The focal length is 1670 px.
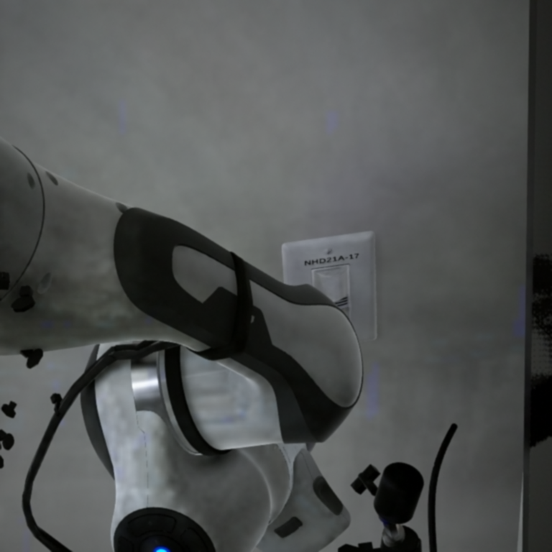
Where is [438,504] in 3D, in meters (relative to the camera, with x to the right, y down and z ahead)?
(0.156, 0.219, 1.606)

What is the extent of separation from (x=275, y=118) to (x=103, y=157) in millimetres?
138

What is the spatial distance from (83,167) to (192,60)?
0.125 m

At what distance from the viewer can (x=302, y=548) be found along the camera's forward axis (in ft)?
3.942

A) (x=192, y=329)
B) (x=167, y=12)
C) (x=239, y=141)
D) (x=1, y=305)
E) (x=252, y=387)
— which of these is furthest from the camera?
(x=239, y=141)

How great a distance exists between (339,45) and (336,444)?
418 millimetres

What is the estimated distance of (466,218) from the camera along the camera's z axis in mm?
1401

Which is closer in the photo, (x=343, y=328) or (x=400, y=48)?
(x=343, y=328)

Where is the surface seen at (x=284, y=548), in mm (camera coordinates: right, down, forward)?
(6, 196, 1203)

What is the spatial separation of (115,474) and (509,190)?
47.4 centimetres

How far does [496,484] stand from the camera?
1602 millimetres

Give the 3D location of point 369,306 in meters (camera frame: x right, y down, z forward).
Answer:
(0.080, 0.026, 1.434)

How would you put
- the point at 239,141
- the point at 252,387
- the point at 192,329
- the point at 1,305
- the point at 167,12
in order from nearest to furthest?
1. the point at 1,305
2. the point at 192,329
3. the point at 252,387
4. the point at 167,12
5. the point at 239,141

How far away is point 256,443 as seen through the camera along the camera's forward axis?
107.4 cm

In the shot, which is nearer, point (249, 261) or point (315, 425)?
point (315, 425)

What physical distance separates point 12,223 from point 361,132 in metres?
0.533

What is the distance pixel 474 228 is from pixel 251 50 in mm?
266

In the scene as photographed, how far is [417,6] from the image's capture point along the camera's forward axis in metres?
1.270

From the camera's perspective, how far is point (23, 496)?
115.1cm

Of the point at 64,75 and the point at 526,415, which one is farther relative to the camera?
the point at 64,75

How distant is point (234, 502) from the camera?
107.7 centimetres

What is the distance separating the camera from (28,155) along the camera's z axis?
129.4cm

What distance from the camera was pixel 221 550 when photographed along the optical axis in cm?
105.4
